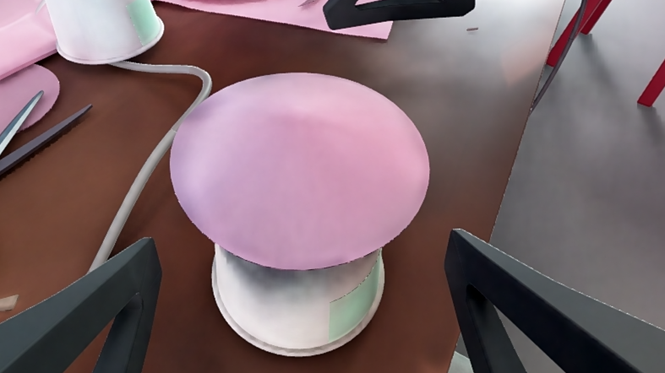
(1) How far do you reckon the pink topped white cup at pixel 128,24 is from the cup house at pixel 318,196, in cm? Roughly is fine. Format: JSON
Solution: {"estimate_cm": 21}
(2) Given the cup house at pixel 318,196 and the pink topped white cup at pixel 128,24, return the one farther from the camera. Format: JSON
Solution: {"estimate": "pink topped white cup"}
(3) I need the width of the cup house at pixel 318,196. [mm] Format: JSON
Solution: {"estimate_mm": 63}
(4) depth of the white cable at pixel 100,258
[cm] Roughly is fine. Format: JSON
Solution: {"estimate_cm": 17}
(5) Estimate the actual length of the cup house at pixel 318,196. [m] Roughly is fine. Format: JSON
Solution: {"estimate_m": 0.10}
